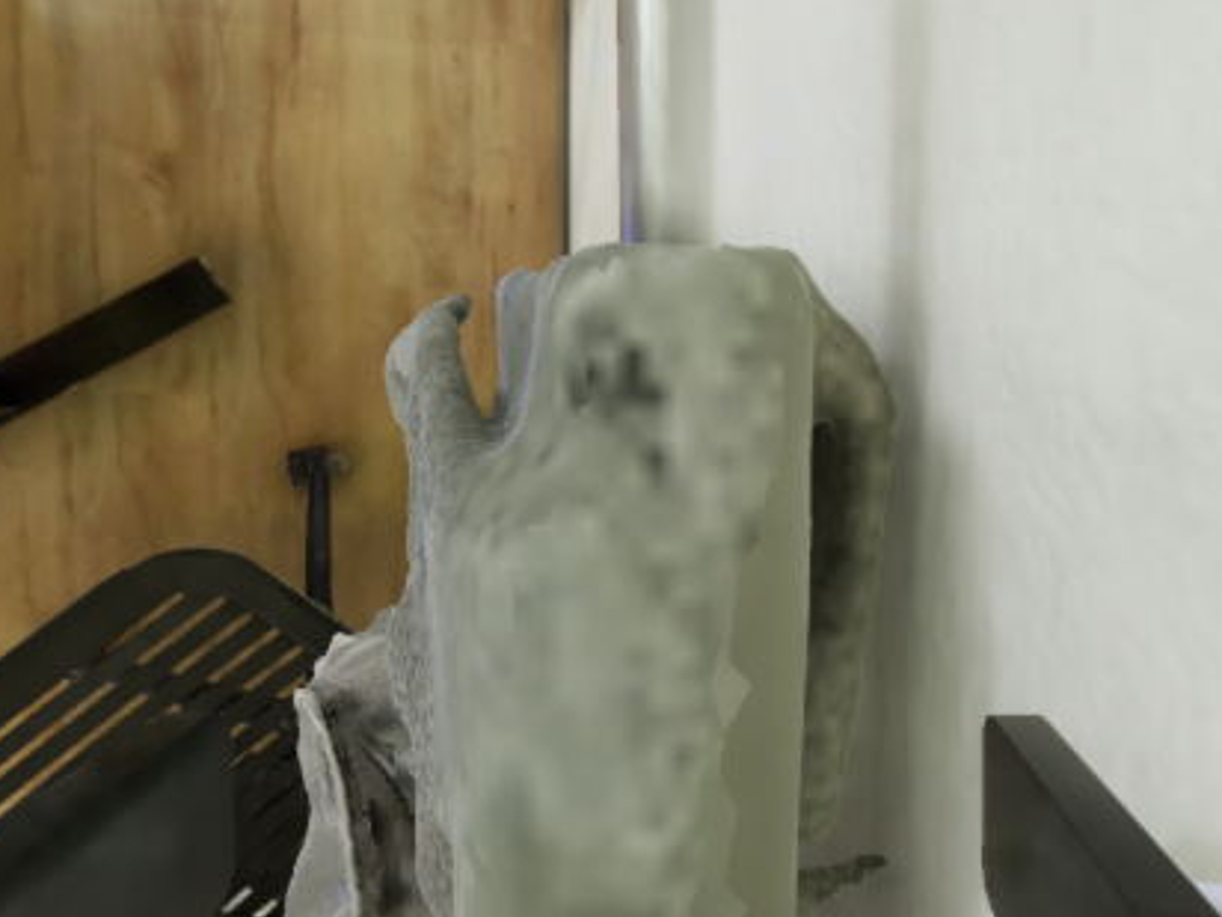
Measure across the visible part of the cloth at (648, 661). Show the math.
Physical size ≈ 12.6 cm
Edge pixels: (385, 661), (863, 661)
Apparent size = 863 − 385 = 478 px
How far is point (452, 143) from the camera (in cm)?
119.6
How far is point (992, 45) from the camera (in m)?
0.167
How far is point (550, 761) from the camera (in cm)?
11.8
